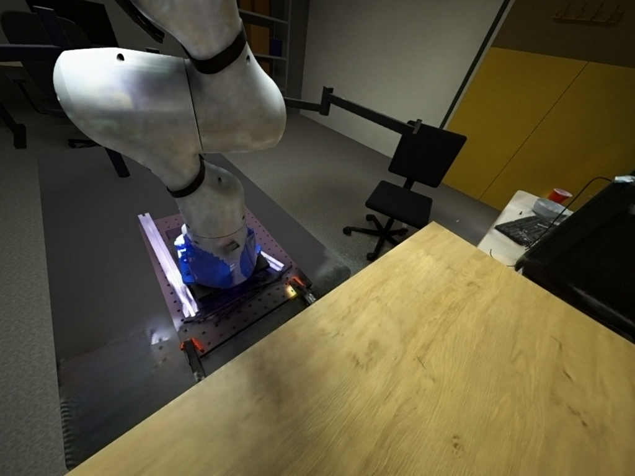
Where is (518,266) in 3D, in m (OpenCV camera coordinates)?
(0.863, 0.124, 0.901)

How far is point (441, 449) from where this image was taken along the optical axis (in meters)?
0.298

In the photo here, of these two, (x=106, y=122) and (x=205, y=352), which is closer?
(x=106, y=122)

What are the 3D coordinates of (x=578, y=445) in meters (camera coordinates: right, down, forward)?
(0.408, 0.325, 0.329)

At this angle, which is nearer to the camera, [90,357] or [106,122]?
[106,122]

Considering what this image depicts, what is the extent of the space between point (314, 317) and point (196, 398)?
211mm

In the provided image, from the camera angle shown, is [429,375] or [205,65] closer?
[205,65]

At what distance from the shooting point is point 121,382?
1.176 ft

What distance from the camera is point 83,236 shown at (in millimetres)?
556

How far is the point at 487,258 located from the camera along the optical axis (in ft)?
2.098

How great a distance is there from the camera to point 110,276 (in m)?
0.489

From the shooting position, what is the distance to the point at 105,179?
742 millimetres

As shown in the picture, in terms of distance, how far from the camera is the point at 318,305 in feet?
1.405

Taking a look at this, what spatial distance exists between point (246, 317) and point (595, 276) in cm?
111.9

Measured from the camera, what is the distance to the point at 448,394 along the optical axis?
35.0 cm

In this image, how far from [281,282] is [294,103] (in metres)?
0.652

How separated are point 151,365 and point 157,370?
0.014m
